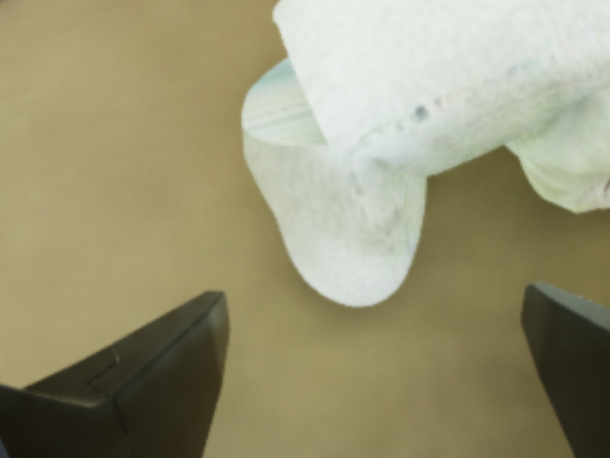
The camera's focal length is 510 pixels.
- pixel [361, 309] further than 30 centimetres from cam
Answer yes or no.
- no
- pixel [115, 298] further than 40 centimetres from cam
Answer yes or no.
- no
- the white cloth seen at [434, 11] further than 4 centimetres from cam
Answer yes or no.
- yes
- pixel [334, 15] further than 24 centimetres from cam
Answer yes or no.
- no
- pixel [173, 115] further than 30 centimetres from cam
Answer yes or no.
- no
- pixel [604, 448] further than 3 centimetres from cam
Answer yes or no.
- yes
